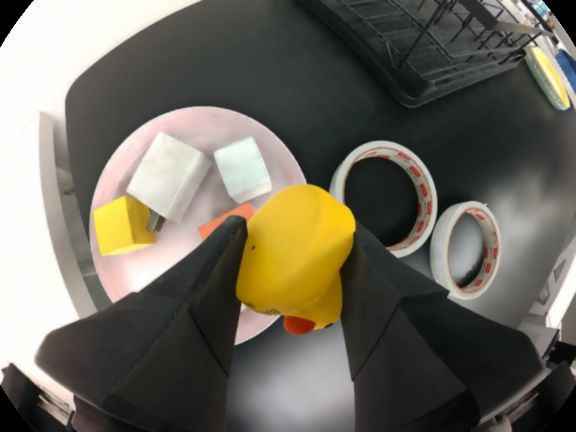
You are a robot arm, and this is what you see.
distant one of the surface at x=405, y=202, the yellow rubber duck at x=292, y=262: surface at x=405, y=202
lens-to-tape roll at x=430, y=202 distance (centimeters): 16.1
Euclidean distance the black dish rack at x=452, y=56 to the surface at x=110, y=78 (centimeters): 34.1
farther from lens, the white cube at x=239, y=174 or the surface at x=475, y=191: surface at x=475, y=191
